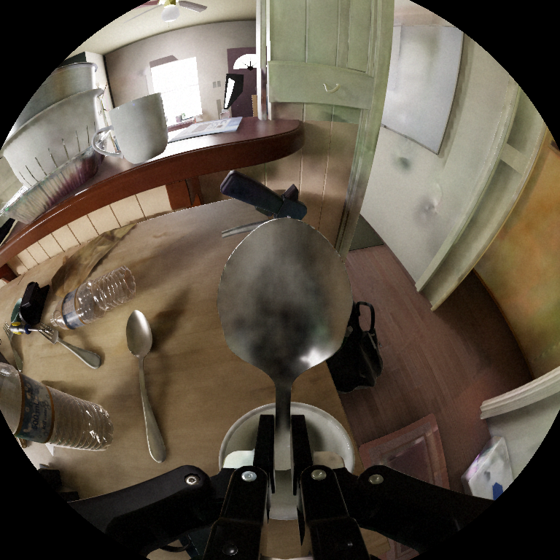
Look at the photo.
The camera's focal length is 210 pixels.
Distance-wise, which is closer to the fingertips: the clear plastic water bottle at [85, 418] or the white cup at [141, 133]?
Answer:
The clear plastic water bottle
Exercise: find the lateral displacement from the fingertips to the clear plastic bottle at [79, 305]. I need it in inches.
Answer:
Left by 11.7 in
Tell me the horizontal and vertical moves to align the end effector with the silver foil tray at [86, 161]. I need it in inches.
Answer:
Left by 12.4 in, up by 10.6 in
In the wrist-mounted camera's picture, how far above or below the tool's aim does the clear plastic bottle at [79, 305] appear in inches?
Answer:
Up by 1.6 in
would 9 in of forward travel leave the gripper short of the clear plastic bottle at [79, 305]
Yes or no?
Answer:
No
Distance from the jaw tips to the silver foil tray at [86, 161] along the approach axis in inches?
Answer:
4.1 in
